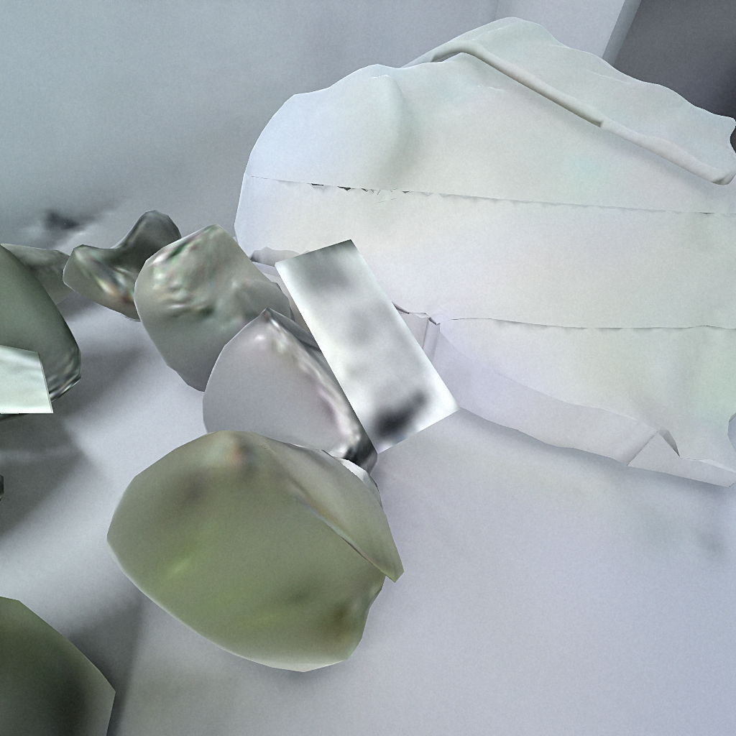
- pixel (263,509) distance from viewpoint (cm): 6.4
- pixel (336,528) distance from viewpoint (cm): 6.4
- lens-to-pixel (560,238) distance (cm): 21.9
